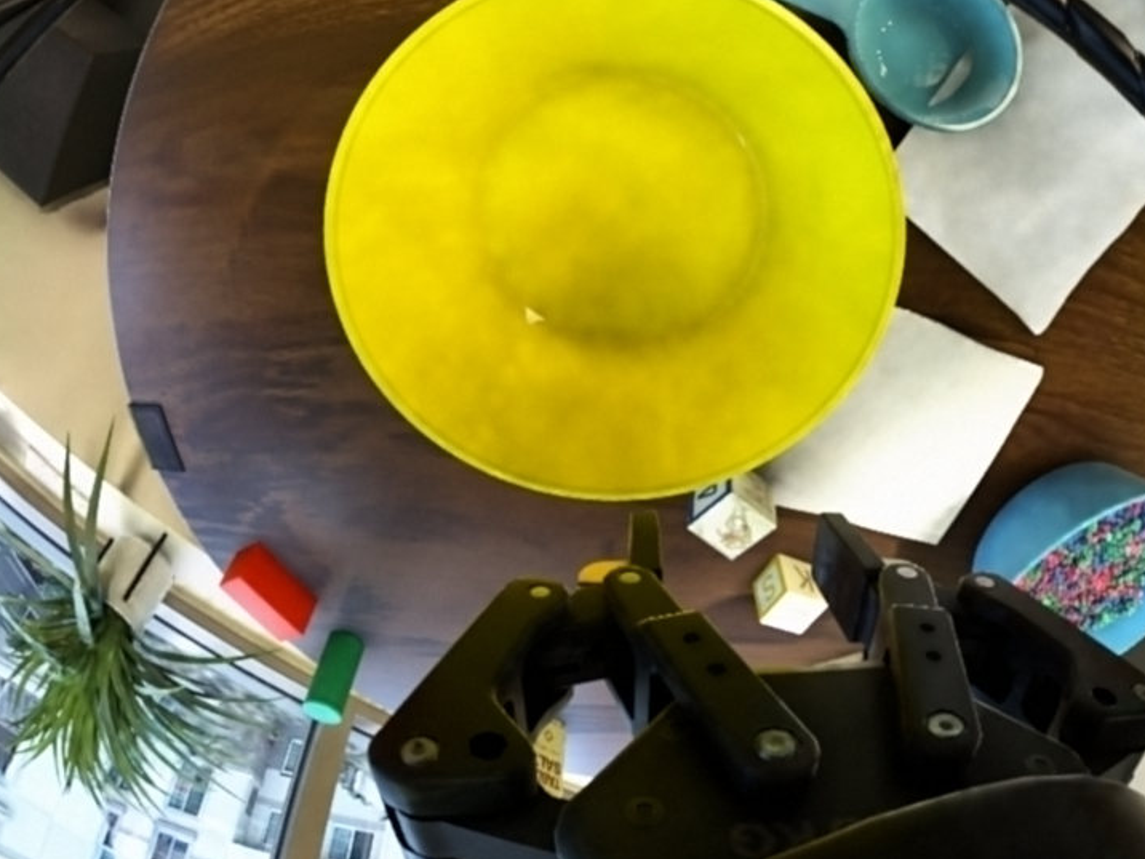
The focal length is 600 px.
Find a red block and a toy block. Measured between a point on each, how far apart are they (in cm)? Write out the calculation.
Red block: at (291, 615), depth: about 33.4 cm
Toy block: at (774, 594), depth: about 32.4 cm
Gap in the image plane: about 29.7 cm
Depth gap = 33.4 - 32.4 = 1.0 cm
Total distance = sqrt(gap in the image plane^2 + depth gap^2) = sqrt(29.7^2 + 1.0^2) = 29.7 cm
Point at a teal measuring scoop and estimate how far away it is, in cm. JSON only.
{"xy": [918, 23], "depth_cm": 15.6}
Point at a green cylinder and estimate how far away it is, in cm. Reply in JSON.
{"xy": [320, 691], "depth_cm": 34.3}
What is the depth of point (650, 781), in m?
0.074
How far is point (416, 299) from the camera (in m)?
0.193
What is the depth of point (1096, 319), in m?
0.235
